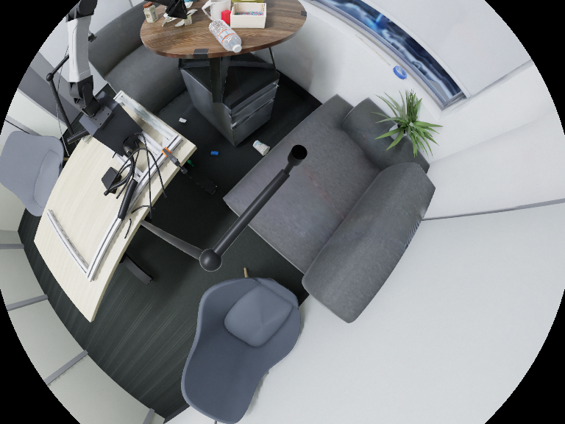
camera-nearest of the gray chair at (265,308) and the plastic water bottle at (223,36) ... The plastic water bottle.
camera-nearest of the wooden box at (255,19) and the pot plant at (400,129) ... The wooden box.
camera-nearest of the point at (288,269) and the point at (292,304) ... The point at (292,304).
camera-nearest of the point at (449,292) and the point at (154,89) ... The point at (449,292).
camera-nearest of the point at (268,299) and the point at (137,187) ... The point at (137,187).
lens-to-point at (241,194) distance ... 114 centimeters.
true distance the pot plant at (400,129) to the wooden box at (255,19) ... 98 centimeters.
